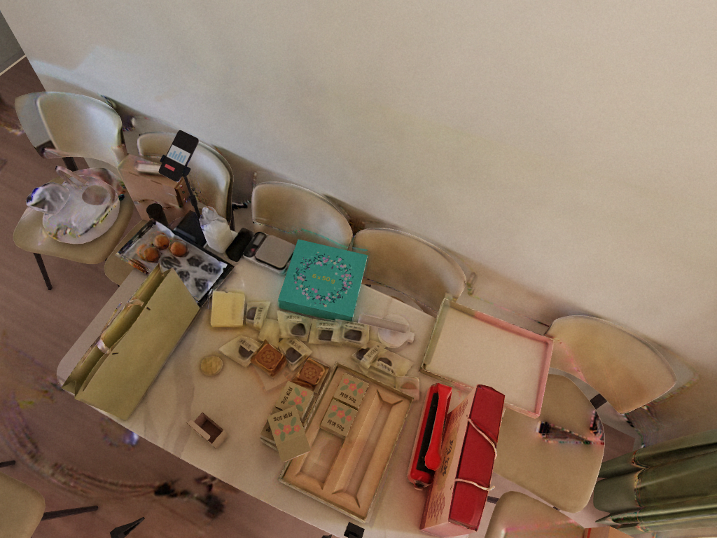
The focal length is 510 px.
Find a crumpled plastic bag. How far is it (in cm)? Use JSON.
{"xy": [71, 214], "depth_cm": 209.9}
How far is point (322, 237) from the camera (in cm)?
201.0
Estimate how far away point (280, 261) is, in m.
1.853
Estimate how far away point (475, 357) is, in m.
1.768
